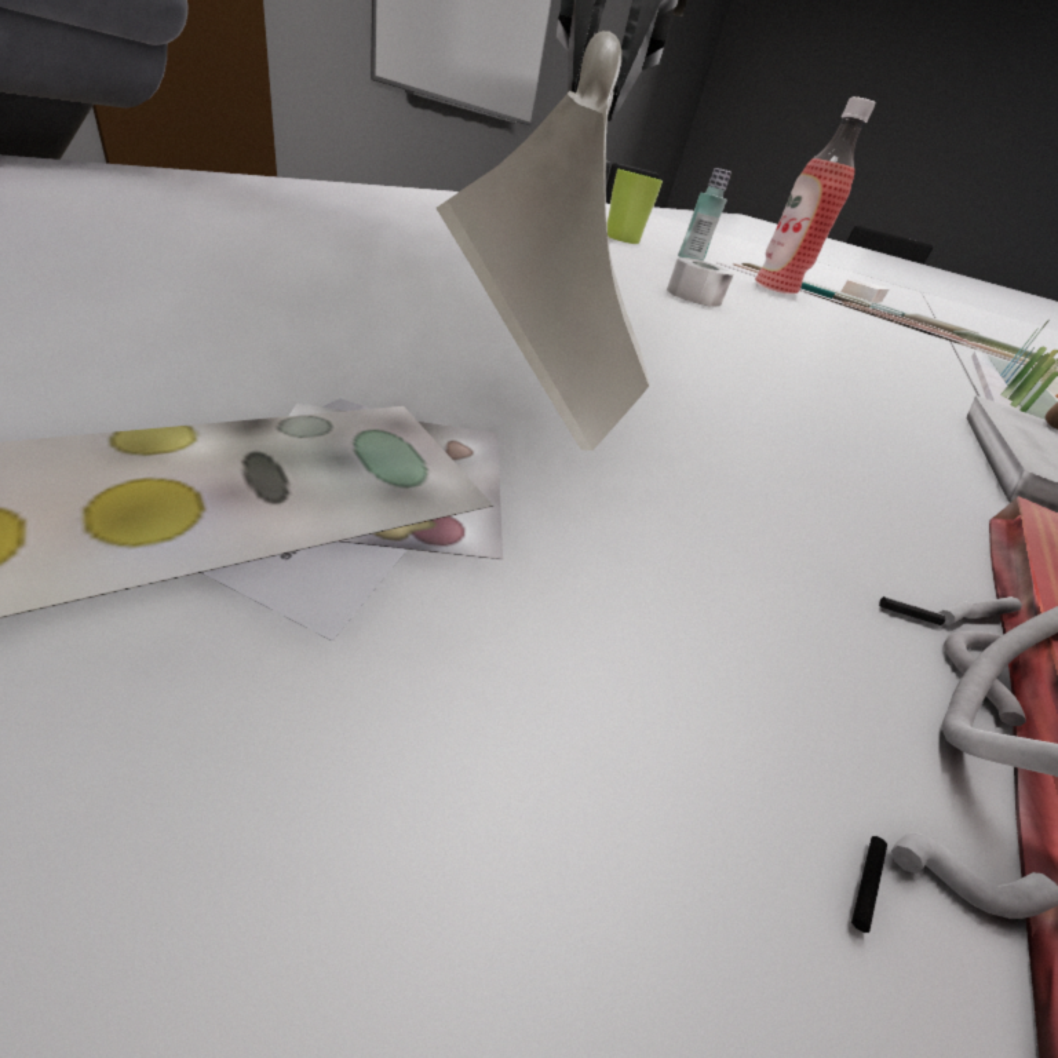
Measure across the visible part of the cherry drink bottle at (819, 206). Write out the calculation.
Real size ~ 6.8 cm
Edges: (790, 192), (837, 215)
Apparent size = sqrt((837 - 790)**2 + (215 - 192)**2) = 52 px
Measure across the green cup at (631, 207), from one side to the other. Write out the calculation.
Real size ~ 6.7 cm
Edges: (610, 202), (651, 213)
Apparent size = sqrt((651 - 610)**2 + (213 - 202)**2) = 42 px
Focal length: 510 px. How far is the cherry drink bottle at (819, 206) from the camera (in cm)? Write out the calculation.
Depth = focal length * real size / apparent size = 510 * 6.8 / 52 = 66.7 cm
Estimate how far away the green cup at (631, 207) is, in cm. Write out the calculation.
Depth = focal length * real size / apparent size = 510 * 6.7 / 42 = 81.4 cm
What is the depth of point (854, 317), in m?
0.700
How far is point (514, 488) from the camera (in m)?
0.190
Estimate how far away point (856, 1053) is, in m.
0.082
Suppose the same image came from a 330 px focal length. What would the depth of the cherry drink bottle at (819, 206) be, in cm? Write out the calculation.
Depth = focal length * real size / apparent size = 330 * 6.8 / 52 = 43.2 cm
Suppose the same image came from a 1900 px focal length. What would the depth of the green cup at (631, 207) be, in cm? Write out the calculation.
Depth = focal length * real size / apparent size = 1900 * 6.7 / 42 = 303.1 cm
